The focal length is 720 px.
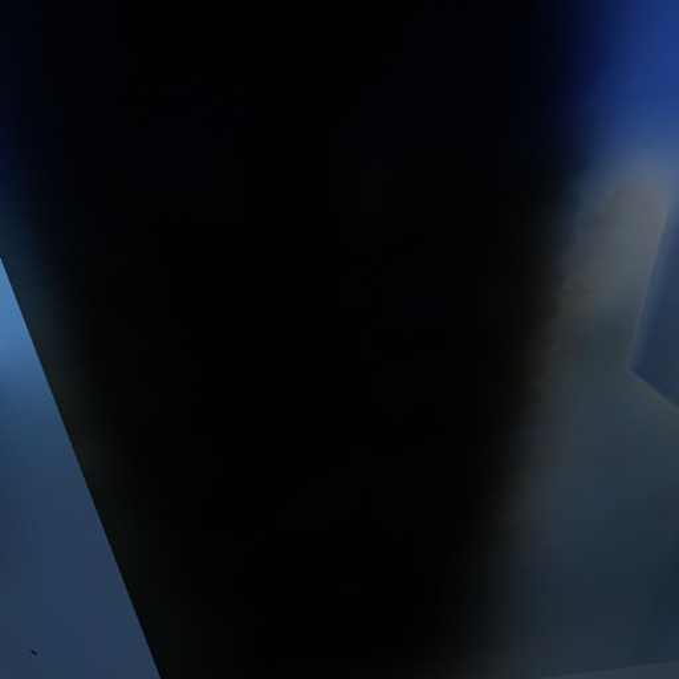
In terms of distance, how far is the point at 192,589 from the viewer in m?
1.349

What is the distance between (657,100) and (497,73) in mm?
200

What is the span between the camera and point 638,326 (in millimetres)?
1064

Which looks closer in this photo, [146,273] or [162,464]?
[146,273]

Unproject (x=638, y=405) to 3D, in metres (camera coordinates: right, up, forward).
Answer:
(0.485, -0.106, 1.169)

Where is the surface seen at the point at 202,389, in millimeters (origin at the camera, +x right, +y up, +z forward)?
(-199, -72, 1046)

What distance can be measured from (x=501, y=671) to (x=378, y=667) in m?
0.305

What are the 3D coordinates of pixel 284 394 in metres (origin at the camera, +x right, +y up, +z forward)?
(-0.082, -0.082, 1.070)

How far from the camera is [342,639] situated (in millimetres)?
1519

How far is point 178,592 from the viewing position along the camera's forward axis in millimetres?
1349

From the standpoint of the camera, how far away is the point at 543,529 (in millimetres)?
1353

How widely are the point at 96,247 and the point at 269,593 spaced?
798 mm

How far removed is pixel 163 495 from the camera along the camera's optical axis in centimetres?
117.8

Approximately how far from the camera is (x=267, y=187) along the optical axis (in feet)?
2.823

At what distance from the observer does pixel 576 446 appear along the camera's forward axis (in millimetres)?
1215

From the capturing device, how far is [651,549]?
1.436 meters

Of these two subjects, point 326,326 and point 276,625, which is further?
point 276,625

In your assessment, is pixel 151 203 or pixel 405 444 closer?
pixel 151 203

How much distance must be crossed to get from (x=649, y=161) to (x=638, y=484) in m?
0.649

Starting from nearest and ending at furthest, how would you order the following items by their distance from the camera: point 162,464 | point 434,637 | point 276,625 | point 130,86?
point 130,86
point 162,464
point 276,625
point 434,637

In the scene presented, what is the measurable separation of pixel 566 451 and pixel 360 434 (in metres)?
0.364

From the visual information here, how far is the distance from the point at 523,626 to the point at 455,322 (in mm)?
879

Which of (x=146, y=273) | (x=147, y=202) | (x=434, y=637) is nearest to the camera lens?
(x=147, y=202)
